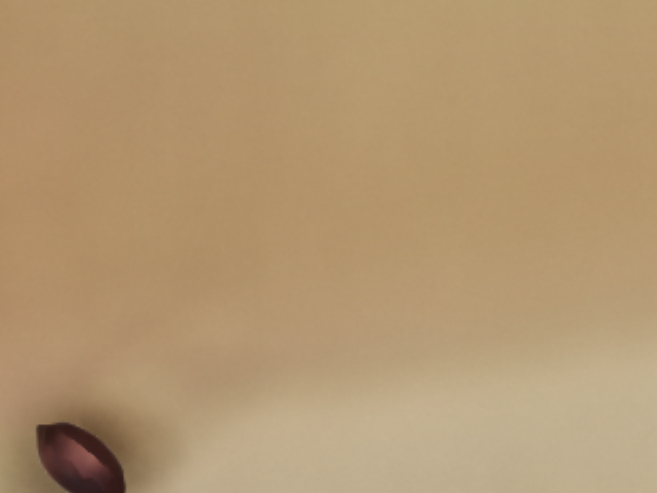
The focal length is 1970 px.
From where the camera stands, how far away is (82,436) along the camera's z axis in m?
0.16

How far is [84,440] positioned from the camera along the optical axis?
15.7cm

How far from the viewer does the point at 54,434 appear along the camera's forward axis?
0.515ft

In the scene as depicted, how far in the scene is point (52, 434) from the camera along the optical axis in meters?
0.16

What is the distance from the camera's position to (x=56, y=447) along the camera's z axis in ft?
0.51

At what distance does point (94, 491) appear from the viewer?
0.16 m
